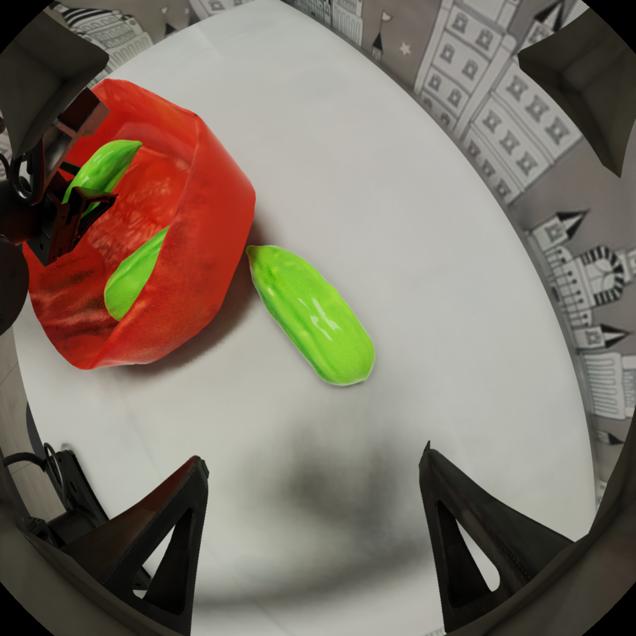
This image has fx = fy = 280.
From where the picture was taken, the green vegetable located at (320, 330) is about 17.3 cm away.
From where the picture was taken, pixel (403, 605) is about 18.5 cm away.
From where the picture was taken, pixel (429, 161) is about 22.8 cm away.
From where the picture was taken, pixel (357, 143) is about 23.4 cm away.
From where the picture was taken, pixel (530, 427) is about 19.9 cm away.
